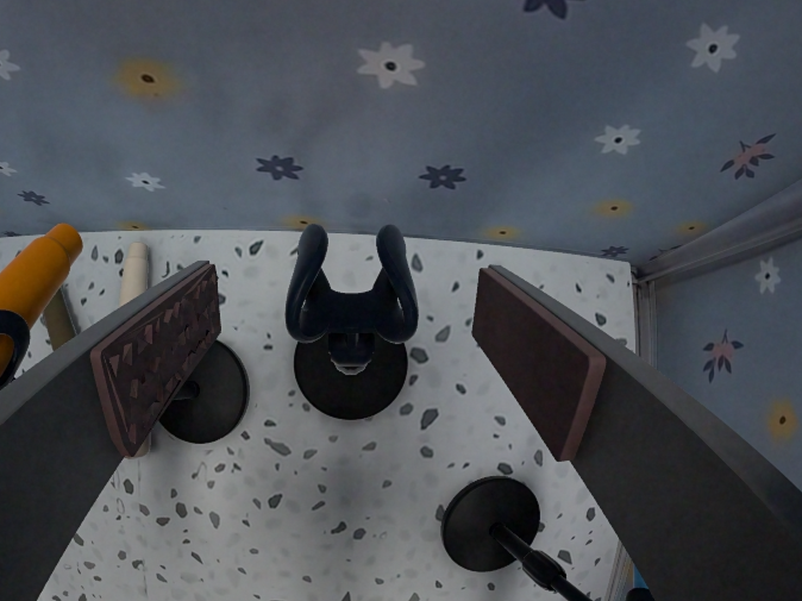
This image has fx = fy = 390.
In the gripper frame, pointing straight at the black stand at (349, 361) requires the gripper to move down.
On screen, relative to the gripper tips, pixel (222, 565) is lower.
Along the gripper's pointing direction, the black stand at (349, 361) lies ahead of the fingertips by 3.3 cm.
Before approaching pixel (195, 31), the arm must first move 7.9 cm left and 11.5 cm up.
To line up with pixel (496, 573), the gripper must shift right.
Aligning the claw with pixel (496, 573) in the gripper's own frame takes 16.3 cm right and 37.0 cm down.
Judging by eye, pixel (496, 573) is 35.7 cm from the camera.
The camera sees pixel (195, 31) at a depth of 15.1 cm.
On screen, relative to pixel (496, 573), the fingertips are higher.
